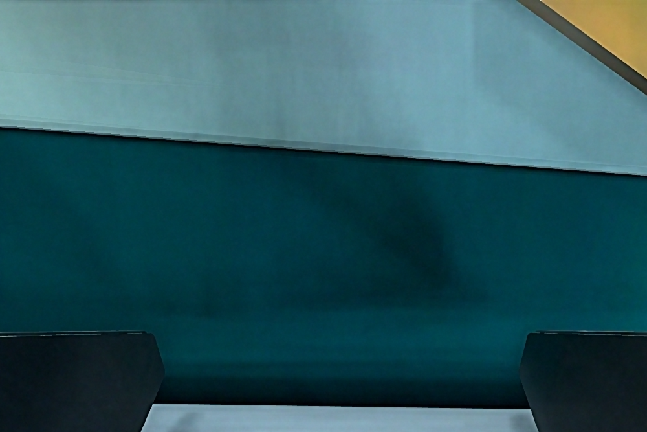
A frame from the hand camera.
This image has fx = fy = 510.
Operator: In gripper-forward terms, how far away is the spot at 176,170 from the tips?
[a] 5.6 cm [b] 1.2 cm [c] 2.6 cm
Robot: [c]
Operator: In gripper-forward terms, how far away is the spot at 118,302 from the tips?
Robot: 1.8 cm
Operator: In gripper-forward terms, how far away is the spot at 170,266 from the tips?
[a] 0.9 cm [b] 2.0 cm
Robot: [b]
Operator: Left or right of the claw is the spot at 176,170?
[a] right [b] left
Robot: [b]
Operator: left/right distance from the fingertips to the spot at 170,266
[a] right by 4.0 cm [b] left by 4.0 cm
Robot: [b]
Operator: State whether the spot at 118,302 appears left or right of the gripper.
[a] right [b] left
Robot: [b]
